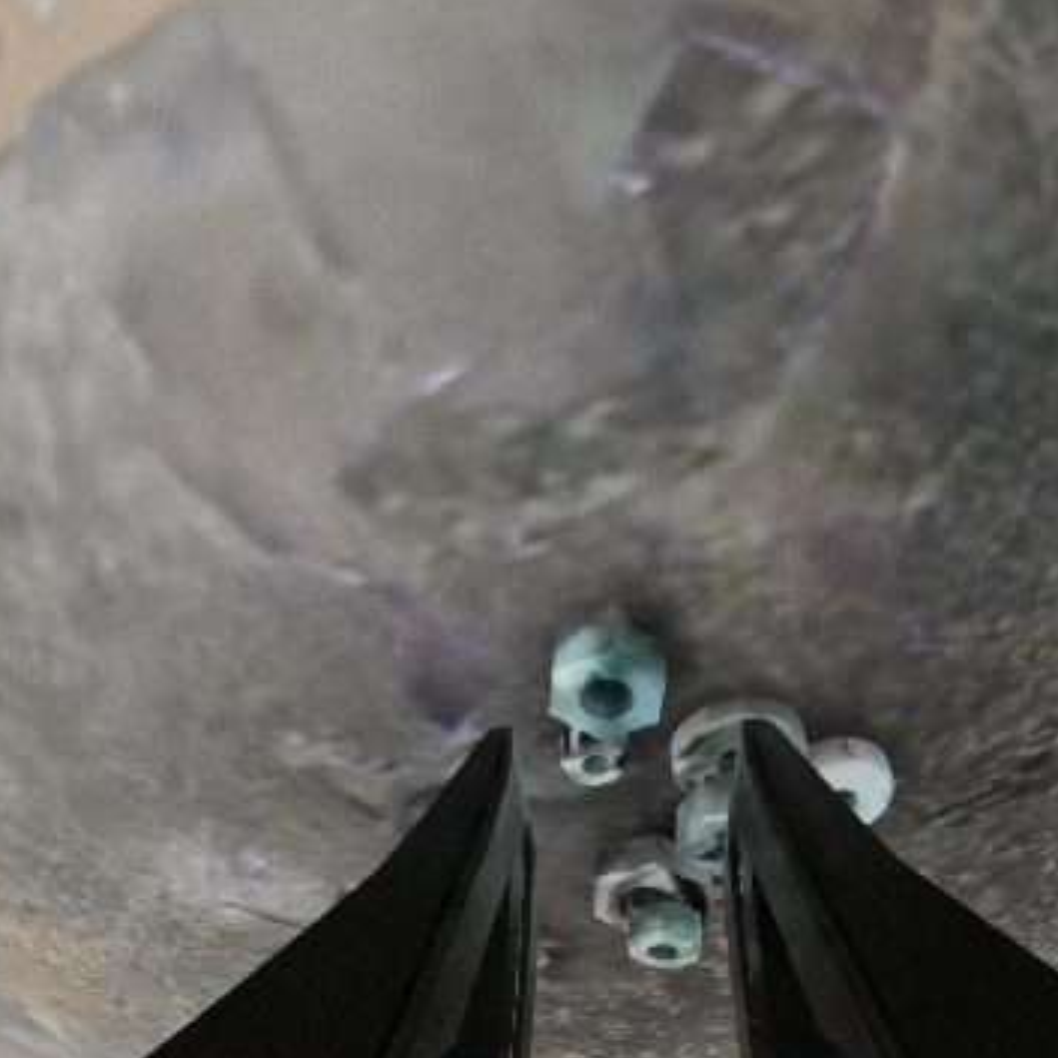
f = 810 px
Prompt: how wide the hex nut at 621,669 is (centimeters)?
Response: 1.6

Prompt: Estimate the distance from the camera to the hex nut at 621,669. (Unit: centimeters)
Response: 11.0

